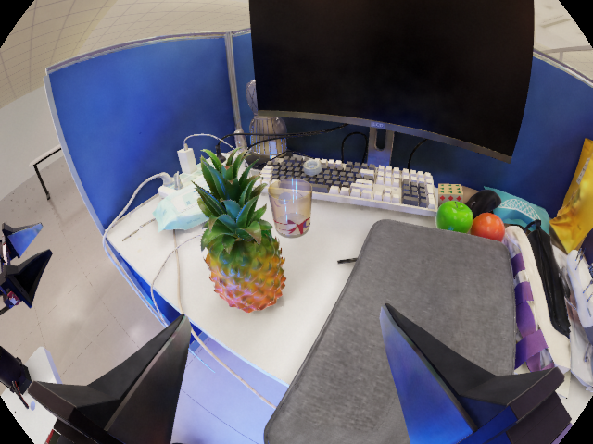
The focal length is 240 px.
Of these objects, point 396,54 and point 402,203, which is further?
point 402,203

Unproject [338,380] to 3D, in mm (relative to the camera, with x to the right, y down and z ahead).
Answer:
(47, 177, 219)

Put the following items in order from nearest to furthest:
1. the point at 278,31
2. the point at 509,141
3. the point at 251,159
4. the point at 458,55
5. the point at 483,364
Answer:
the point at 483,364 < the point at 458,55 < the point at 509,141 < the point at 278,31 < the point at 251,159

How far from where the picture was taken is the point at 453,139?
0.388 m

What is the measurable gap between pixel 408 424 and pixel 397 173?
0.553 m

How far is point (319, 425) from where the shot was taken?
177 millimetres

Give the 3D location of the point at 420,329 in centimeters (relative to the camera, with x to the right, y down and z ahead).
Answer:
(4.7, 4.1, 7.4)

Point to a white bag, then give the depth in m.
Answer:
[529,324], 0.203 m

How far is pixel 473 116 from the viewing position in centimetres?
33.9

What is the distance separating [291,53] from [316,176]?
30.3 centimetres

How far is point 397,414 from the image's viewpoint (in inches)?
7.07

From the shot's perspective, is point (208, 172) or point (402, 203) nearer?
point (208, 172)

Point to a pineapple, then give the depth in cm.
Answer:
(241,244), 26.7 cm

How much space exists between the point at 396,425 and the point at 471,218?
385 mm

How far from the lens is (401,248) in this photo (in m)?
0.370

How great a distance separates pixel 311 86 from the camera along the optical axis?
46.9cm

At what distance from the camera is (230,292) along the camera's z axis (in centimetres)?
28.0

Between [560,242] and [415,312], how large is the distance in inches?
19.75

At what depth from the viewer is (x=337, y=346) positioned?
0.254 metres

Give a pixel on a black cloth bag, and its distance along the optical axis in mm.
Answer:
(553, 269), 244 mm

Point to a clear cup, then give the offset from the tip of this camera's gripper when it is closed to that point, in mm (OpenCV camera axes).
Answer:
[292,215], offset (1, -58, 308)
